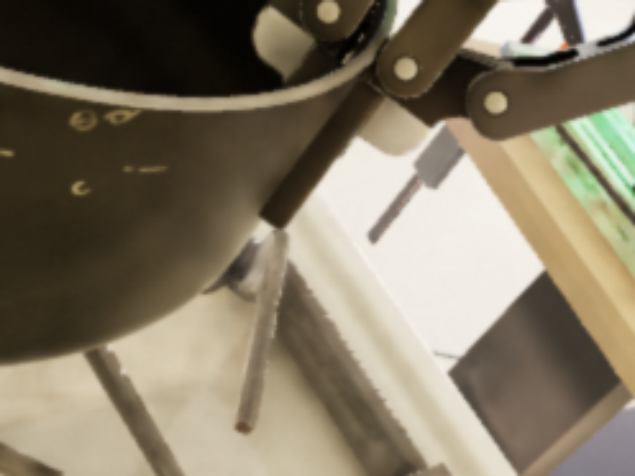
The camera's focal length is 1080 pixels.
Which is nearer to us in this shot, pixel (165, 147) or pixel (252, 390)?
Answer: pixel (165, 147)
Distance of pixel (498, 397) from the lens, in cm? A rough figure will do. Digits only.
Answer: 88
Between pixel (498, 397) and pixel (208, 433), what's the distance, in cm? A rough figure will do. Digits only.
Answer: 50
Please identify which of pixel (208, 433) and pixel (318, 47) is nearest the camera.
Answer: pixel (318, 47)
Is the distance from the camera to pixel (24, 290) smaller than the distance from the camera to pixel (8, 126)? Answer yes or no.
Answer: No.
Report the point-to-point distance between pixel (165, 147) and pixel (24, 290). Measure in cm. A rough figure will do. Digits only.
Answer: 4
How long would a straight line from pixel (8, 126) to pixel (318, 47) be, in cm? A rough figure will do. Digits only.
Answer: 7
